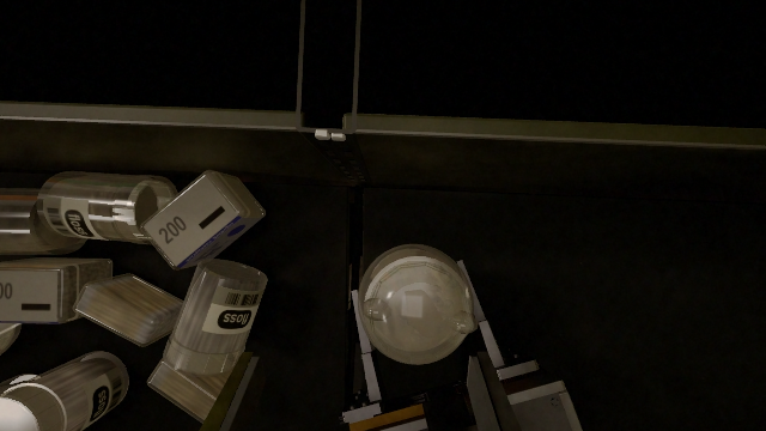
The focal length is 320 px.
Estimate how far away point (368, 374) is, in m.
0.213
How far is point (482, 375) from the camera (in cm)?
11.4
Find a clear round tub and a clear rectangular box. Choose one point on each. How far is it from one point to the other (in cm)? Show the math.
Clear round tub: at (216, 326), depth ≈ 25.8 cm
Clear rectangular box: at (141, 321), depth ≈ 26.7 cm
Gap in the image plane ≈ 6.7 cm
Depth gap = 26.7 − 25.8 = 0.9 cm
Distance = √(gap in the image plane² + depth gap²) = √(6.7² + 0.9²) = 6.8 cm
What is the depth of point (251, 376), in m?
0.113
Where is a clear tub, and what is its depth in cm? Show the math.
Location: (66, 192)
Opposite edges: (83, 238), (88, 172)
Size in the image = √((88 − 83)² + (238 − 172)²) = 66 px
Physical size ≈ 5.7 cm
Distance = focal length × physical size ÷ size in the image = 320 × 5.7 ÷ 66 = 27.6 cm
